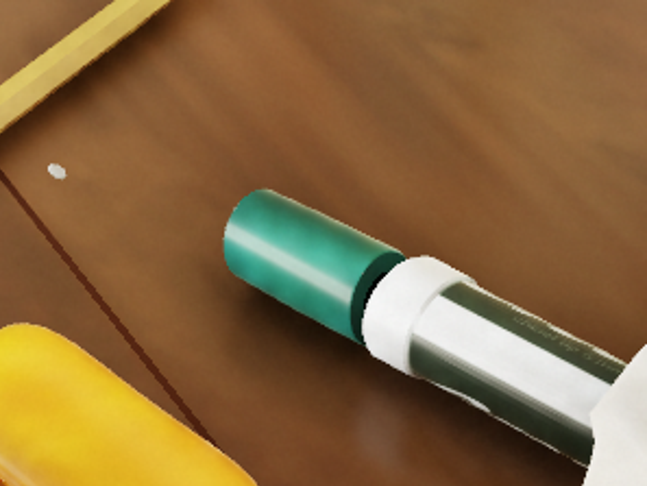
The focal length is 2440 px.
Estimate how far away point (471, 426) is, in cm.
38.1
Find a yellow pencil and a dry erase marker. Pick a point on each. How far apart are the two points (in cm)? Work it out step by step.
Yellow pencil: at (136, 14), depth ≈ 47.3 cm
Dry erase marker: at (423, 338), depth ≈ 37.7 cm
Gap across the image ≈ 7.5 cm
Depth gap = 47.3 - 37.7 = 9.6 cm
Distance = sqrt(gap across the image^2 + depth gap^2) = sqrt(7.5^2 + 9.6^2) = 12.2 cm
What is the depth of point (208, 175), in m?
0.438
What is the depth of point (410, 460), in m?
0.374
